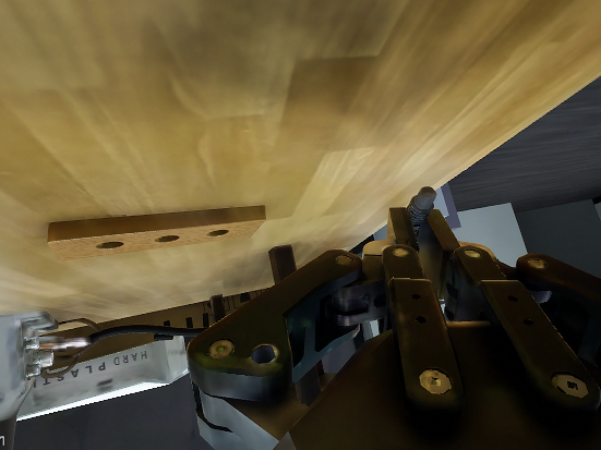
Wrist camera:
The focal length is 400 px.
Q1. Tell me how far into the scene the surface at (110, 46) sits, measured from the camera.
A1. 4.1 inches.

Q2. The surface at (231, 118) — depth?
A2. 5.9 inches.

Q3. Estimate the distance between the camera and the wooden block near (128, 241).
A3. 9.5 inches.

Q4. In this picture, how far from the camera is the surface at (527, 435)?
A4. 2.7 inches.

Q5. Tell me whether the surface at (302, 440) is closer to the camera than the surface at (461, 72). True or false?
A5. True.

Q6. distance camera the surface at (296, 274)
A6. 4.6 inches.

